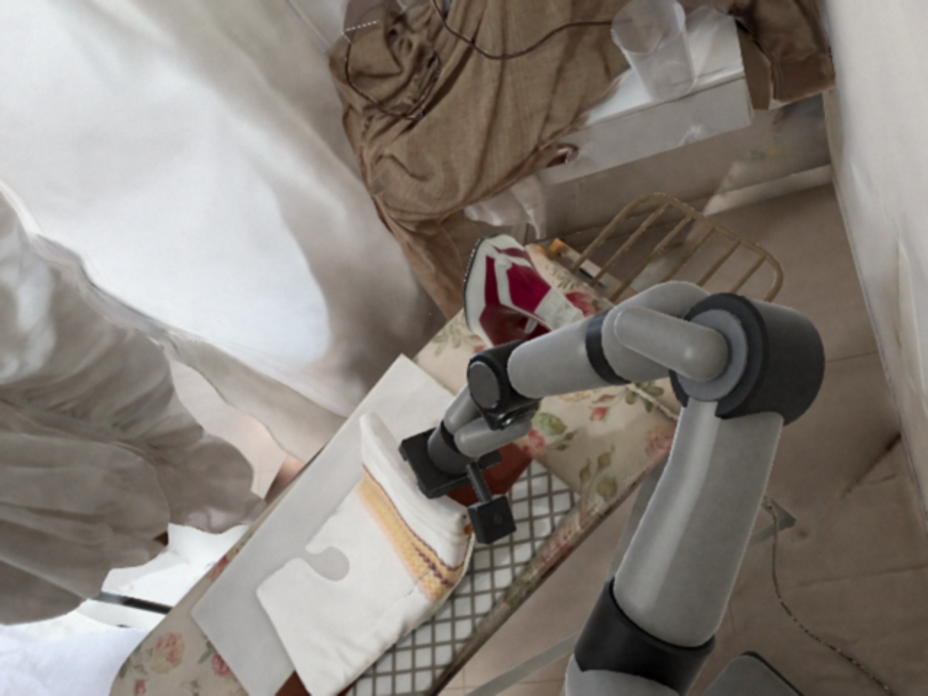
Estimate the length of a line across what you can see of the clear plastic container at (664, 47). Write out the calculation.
Real span: about 9.0 cm
Edges: (624, 55), (688, 44)
Span in the image = sqrt((688 - 624)^2 + (55 - 44)^2) = 65 px
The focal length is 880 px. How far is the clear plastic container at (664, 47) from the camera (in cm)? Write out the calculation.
Depth = focal length * real span / span in the image = 880 * 9.0 / 65 = 121.8 cm
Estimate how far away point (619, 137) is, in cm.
141.8
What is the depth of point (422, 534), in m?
1.044
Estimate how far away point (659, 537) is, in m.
0.602
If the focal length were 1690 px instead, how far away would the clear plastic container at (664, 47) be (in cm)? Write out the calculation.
Depth = focal length * real span / span in the image = 1690 * 9.0 / 65 = 234.0 cm
